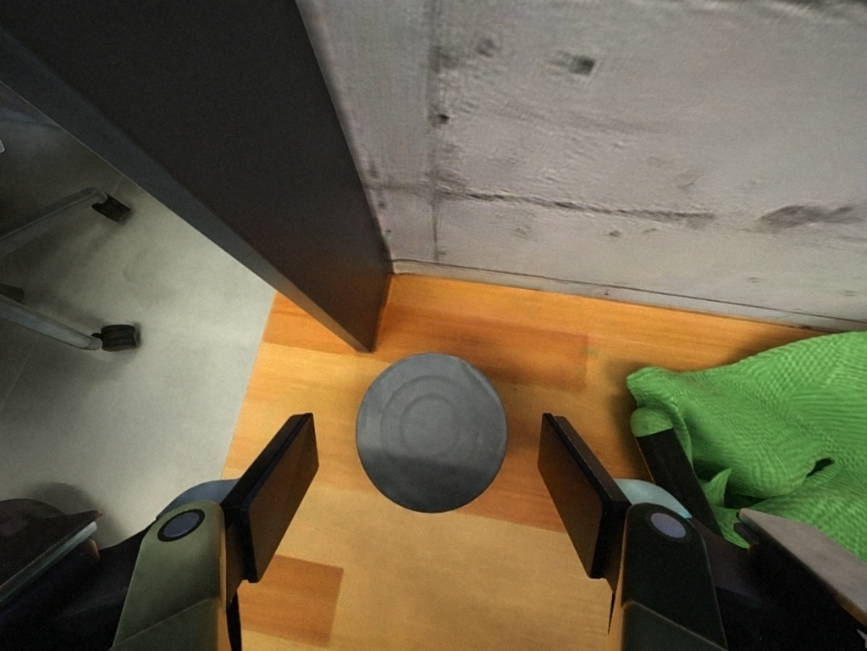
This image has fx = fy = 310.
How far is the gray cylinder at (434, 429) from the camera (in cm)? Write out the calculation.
Actual span ≈ 4.2 cm
Edges: (376, 488), (486, 378)
Span in pixels = √((486 − 376)² + (488 − 378)²) = 156 px
Depth = focal length × actual span / span in pixels = 310 × 4.2 / 156 = 8.3 cm
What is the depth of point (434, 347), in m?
0.15
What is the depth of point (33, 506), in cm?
60.6
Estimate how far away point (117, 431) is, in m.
0.71
